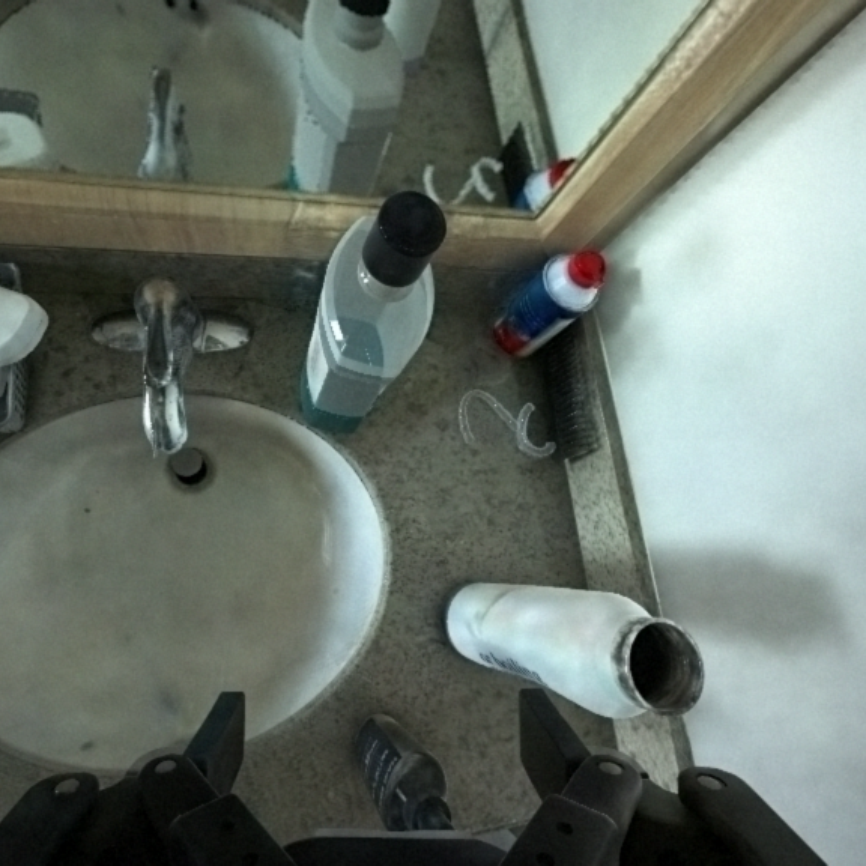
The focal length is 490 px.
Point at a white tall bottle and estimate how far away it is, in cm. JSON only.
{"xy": [605, 633], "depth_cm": 28.8}
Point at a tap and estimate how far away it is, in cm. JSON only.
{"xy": [166, 308], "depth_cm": 41.0}
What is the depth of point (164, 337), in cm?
39.5
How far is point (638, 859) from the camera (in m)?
0.101
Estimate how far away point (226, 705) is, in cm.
14.2
